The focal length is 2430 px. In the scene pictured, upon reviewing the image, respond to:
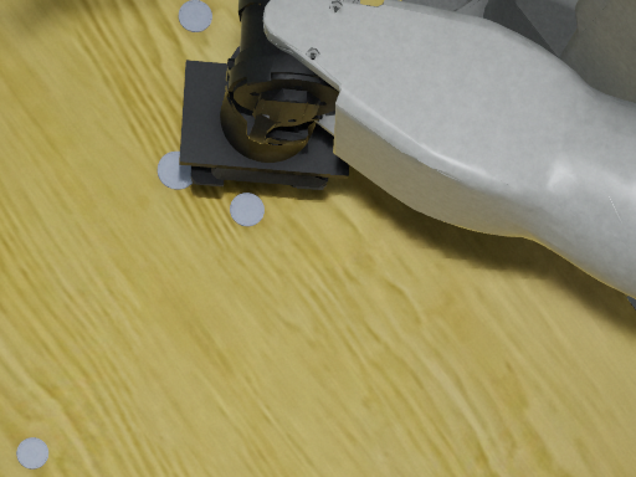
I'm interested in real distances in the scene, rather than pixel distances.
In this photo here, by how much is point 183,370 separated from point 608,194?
0.354 m

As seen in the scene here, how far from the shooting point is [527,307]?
1.566 meters

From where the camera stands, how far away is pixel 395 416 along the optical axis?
5.034 feet

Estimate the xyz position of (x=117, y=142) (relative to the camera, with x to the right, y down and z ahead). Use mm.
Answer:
(-129, -62, 1562)

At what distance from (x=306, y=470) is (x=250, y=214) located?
16.9cm

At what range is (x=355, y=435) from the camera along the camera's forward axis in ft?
5.011

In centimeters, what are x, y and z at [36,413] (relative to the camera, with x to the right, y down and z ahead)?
(-17.4, 10.8, 150.5)

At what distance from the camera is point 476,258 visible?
1.571 m

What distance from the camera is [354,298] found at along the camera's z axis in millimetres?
1553

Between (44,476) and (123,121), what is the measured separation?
0.778 feet

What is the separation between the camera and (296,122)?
1.358 metres

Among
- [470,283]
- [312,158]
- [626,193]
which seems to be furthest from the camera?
[470,283]

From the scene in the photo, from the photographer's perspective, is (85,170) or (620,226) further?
(85,170)

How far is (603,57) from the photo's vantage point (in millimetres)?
1573

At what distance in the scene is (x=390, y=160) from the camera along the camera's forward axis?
1.318 m

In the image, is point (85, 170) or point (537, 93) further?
point (85, 170)

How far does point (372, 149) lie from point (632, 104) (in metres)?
0.143
